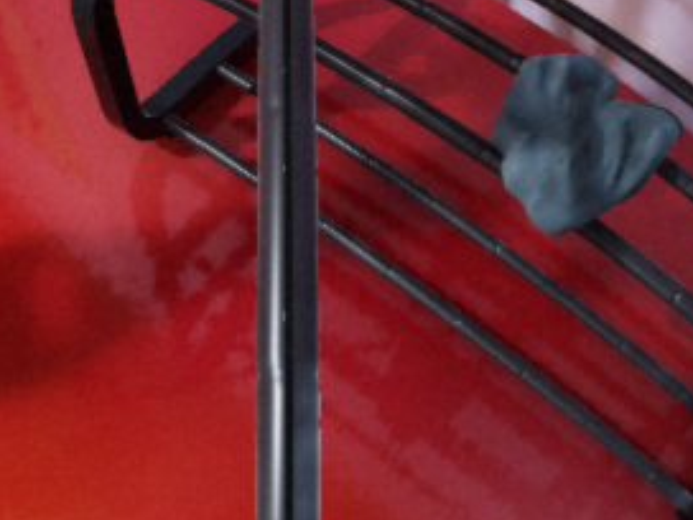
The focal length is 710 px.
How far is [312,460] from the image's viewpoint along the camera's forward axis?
118 millimetres

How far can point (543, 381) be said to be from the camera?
1.329ft

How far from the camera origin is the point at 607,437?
39.3 cm

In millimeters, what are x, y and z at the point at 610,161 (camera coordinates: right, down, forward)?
(108, -43, 280)

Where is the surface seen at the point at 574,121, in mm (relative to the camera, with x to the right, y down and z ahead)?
(96, -60, 289)

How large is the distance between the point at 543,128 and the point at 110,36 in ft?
0.782

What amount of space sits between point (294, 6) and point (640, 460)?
35.2 centimetres

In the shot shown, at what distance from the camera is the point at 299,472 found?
0.116 m

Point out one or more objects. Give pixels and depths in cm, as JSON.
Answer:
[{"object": "black metal rod", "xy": [291, 261], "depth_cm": 12.5}]

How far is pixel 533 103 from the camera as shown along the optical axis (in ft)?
0.975

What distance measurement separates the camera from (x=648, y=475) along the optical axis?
1.266 ft

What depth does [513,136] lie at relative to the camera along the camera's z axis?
0.941 ft

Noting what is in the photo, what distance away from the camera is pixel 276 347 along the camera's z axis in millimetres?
121
